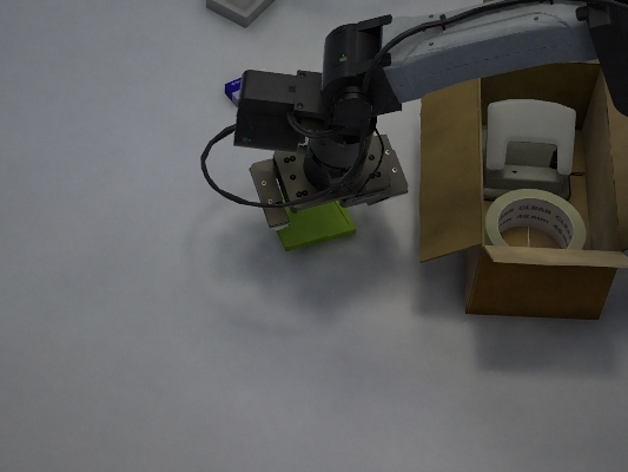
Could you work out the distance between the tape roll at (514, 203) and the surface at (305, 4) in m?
0.4 m

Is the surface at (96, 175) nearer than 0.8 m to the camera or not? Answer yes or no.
No

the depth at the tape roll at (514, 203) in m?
1.6 m

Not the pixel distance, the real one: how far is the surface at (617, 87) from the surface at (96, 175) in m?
0.6 m

